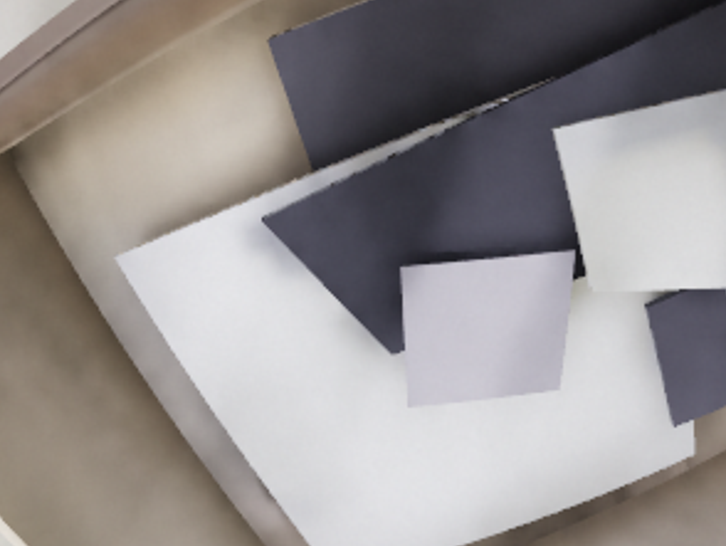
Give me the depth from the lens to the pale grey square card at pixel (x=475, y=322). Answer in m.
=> 0.148 metres
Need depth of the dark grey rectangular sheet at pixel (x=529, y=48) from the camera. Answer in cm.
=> 13.1 centimetres
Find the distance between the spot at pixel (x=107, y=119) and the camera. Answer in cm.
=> 15.0 centimetres
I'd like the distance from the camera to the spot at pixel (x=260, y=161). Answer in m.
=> 0.153 metres
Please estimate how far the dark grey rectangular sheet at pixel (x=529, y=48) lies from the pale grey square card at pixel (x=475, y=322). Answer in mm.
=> 61 millimetres
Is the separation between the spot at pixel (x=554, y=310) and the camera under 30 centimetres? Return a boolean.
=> True
